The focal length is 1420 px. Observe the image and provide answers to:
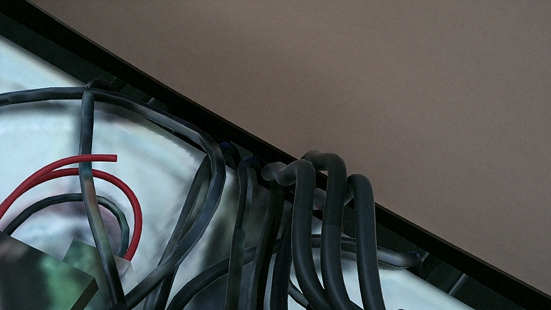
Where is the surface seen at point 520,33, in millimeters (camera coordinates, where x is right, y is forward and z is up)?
(83, 481, 41)

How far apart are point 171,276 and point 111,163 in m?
0.062

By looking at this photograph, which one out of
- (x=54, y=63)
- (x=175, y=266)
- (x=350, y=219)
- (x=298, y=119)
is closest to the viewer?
(x=175, y=266)

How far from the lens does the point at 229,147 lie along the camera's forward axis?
1.563 ft

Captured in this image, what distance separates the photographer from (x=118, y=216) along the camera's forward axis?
1.480 feet

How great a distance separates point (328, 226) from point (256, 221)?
0.349ft

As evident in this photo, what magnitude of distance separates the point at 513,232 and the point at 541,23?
0.281 feet

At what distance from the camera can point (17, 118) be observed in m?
0.495

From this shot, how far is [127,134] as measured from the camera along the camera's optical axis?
1.596 ft

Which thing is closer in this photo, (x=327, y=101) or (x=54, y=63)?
(x=327, y=101)

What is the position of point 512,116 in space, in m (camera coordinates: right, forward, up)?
(0.077, 0.461, 0.013)

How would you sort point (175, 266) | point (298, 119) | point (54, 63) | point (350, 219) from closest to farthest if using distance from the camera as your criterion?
point (175, 266) < point (298, 119) < point (350, 219) < point (54, 63)

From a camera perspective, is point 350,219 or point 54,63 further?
point 54,63

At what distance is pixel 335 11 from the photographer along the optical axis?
0.494 m

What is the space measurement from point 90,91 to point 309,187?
14.1cm

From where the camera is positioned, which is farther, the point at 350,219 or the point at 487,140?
the point at 350,219

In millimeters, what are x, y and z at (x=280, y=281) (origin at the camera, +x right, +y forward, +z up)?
(1, 407, -36)

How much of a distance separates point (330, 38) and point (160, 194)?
80mm

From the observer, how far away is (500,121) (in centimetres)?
46.0

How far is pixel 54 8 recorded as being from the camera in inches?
19.61

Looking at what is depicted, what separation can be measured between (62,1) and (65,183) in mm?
68

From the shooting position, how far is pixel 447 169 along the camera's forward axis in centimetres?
45.1

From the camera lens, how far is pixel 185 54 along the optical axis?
48.7 centimetres
